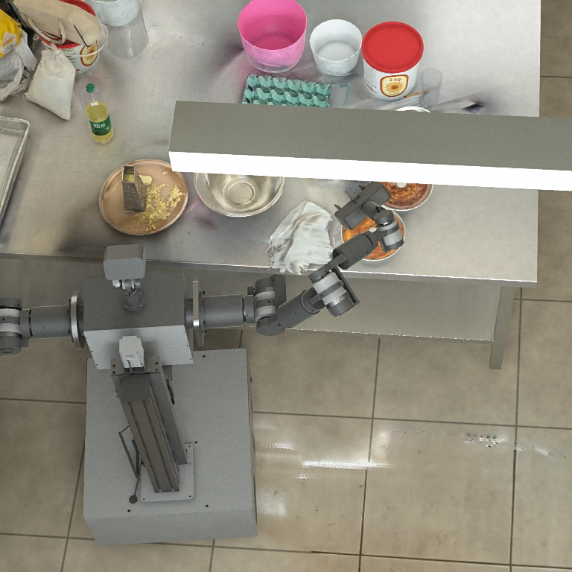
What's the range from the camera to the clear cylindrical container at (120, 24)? In this image, the depth of the clear cylindrical container at (120, 24) is roughly 16.6 feet.
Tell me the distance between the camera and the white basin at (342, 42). The white basin at (342, 42) lies at roughly 16.4 feet from the camera.
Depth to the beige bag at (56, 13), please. The picture puts the beige bag at (56, 13) at a depth of 15.5 feet.
